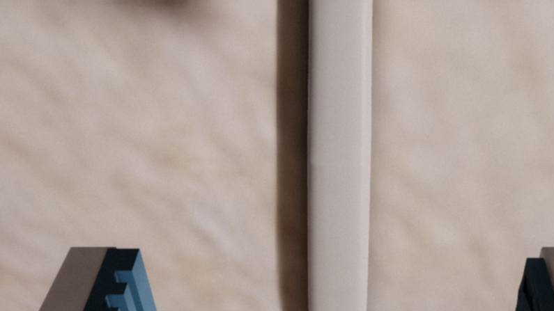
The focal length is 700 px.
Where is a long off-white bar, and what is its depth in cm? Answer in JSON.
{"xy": [345, 44], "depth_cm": 11.9}
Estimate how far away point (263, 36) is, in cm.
12.5
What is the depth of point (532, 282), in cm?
8.6
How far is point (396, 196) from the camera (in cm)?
15.0
